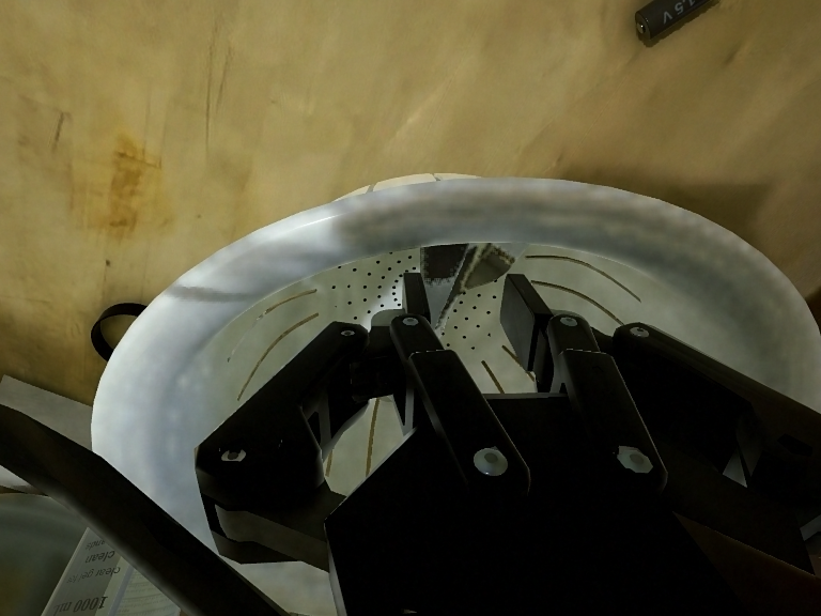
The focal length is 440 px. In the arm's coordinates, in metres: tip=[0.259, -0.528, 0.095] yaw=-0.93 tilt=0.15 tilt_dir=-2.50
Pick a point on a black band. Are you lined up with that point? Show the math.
Black band: at (95, 339)
Where the gripper would land: (452, 263)
Error right in the picture ≈ -0.232 m
Error up in the picture ≈ -0.107 m
Picture right, in the arm's axes = (cos(yaw), sin(yaw)) = (cos(-0.93), sin(-0.93)) = (0.598, -0.802)
Picture up, in the arm's axes = (-sin(yaw), cos(yaw)) = (0.802, 0.598)
Move = error right × picture right + error up × picture up = -0.232 × (0.598, -0.802) + (-0.107) × (0.802, 0.598) = (-0.225, 0.122) m
Target = tip + move = (0.259, -0.528) + (-0.225, 0.122) = (0.034, -0.406) m
Distance to move = √((-0.225)² + 0.122²) = 0.256 m
Lined up (within 0.02 m)? 0.256 ≥ 0.02, so no
